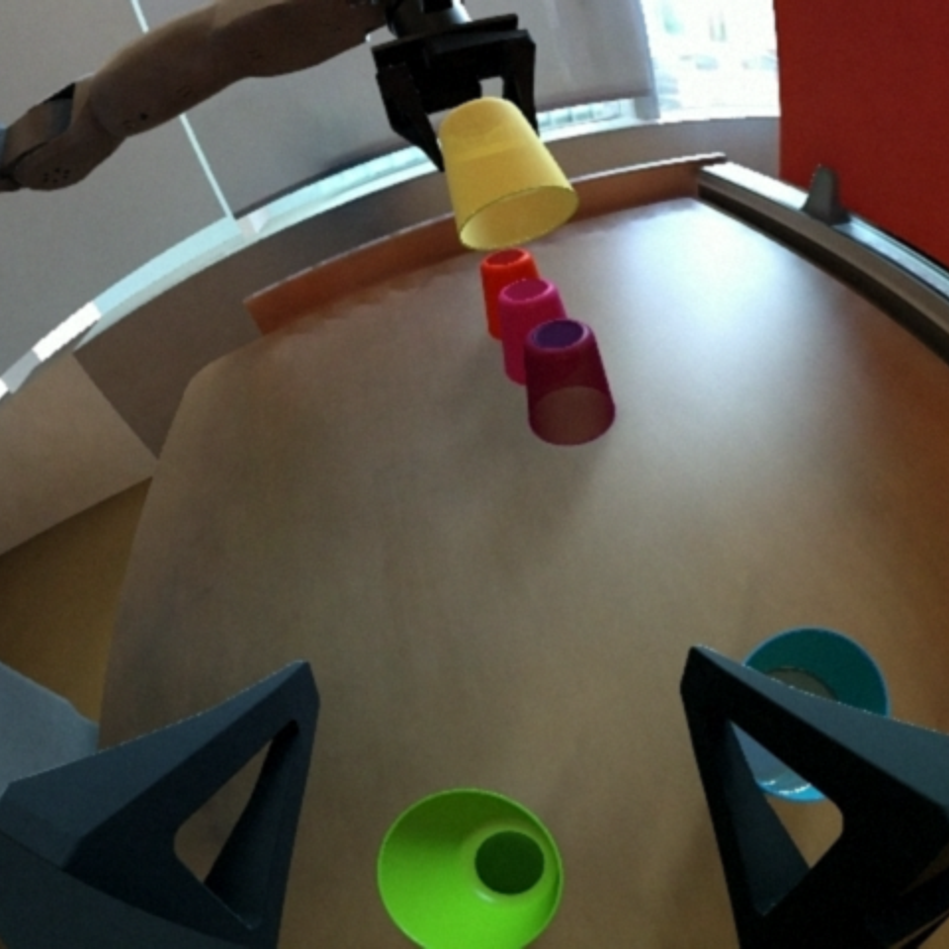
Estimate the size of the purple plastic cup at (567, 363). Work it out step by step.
Real size ≈ 10.1 cm
Edges: (564, 318), (573, 444)
Apparent size = sqrt((573 - 564)^2 + (444 - 318)^2) = 126 px
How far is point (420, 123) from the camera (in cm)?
24.7
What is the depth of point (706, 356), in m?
0.432
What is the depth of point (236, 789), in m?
0.261
